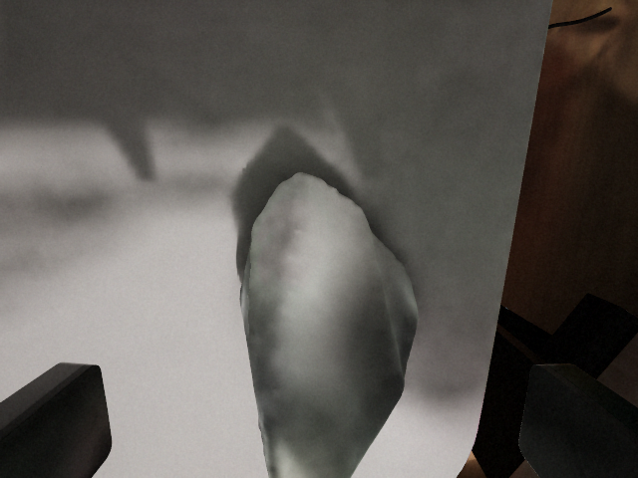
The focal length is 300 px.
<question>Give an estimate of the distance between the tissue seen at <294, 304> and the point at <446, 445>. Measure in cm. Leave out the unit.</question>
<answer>14.7</answer>
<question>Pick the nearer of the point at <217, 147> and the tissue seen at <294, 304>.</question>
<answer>tissue seen at <294, 304></answer>
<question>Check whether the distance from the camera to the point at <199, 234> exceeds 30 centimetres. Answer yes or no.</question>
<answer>no</answer>
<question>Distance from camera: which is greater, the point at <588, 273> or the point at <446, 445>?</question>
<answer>point at <588, 273></answer>
